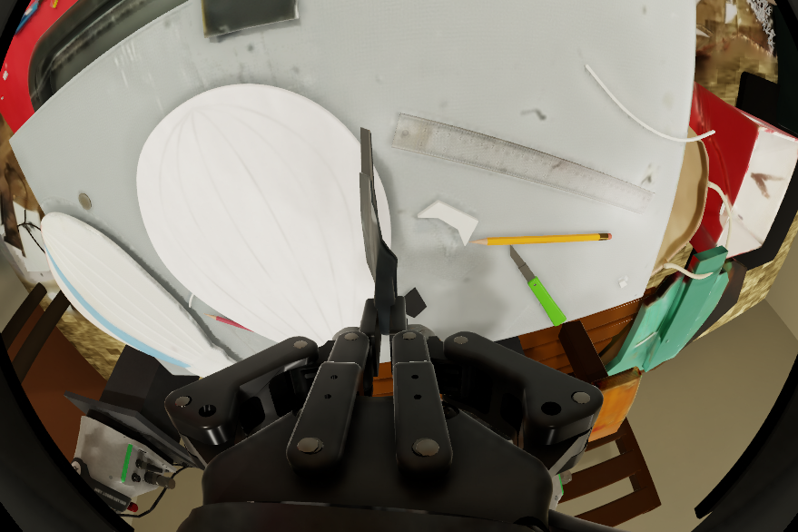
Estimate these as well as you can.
The fingertips will meet the white foam balloon at (127, 295) after a gripper-frame move of 348 millimetres left, 81 millimetres down and 157 millimetres forward.
In the left-right direction, the ruler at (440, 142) is displaced from the claw by 41 millimetres right.
To be level with the ruler, the gripper must still advance 131 millimetres.
In the gripper frame, the ruler's up/down displacement from the approach line is 90 millimetres up.
